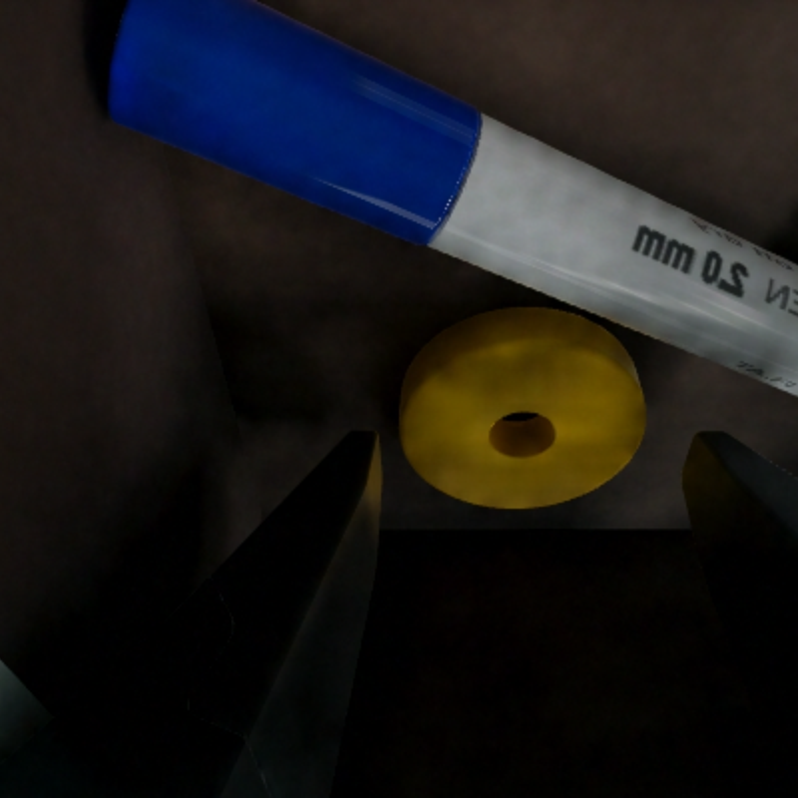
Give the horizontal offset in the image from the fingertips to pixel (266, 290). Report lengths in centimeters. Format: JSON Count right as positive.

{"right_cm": -4}

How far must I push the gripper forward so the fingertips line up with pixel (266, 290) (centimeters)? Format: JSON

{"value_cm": 1}

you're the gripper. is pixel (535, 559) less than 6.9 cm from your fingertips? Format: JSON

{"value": true}

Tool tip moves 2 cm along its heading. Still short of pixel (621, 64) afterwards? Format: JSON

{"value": false}

